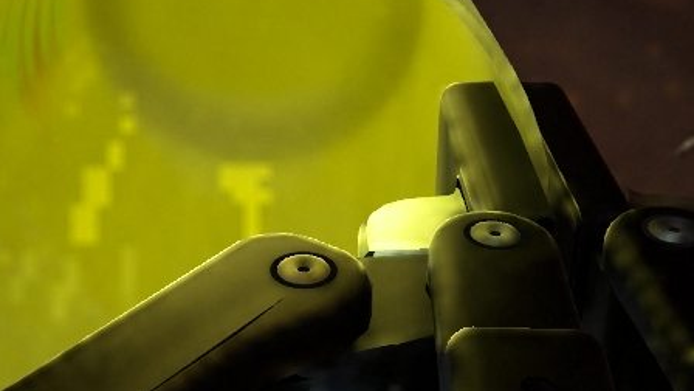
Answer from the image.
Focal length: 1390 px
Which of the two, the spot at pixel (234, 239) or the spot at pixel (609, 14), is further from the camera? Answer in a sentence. Of the spot at pixel (234, 239) and the spot at pixel (609, 14), the one with the larger depth is the spot at pixel (609, 14).
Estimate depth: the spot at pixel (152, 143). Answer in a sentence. The estimated depth of the spot at pixel (152, 143) from the camera is 22.8 centimetres.
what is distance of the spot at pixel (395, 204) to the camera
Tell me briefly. The spot at pixel (395, 204) sits 14.4 centimetres from the camera.
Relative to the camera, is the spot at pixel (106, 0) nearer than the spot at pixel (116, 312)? No
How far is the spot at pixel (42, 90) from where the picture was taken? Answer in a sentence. Measured from the camera, the spot at pixel (42, 90) is 20.6 centimetres away.
